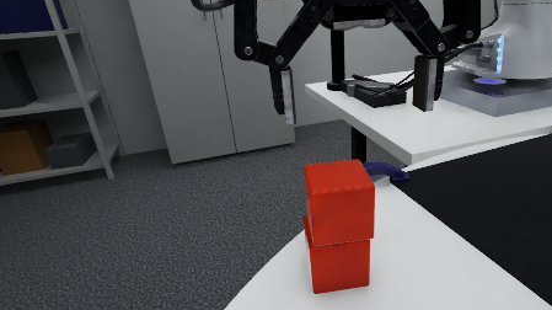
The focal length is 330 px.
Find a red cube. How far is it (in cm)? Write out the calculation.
Position in the image: (343, 215)
Endpoints: (336, 161), (345, 242)
Span in the image = √((345 - 336)² + (242 - 161)²) = 81 px
Real span ≈ 6.6 cm
Distance from the camera = focal length · real span / span in the image = 330 · 6.6 / 81 = 26.9 cm
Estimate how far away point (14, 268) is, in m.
1.47
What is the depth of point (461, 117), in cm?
65.5
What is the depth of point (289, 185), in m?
2.01
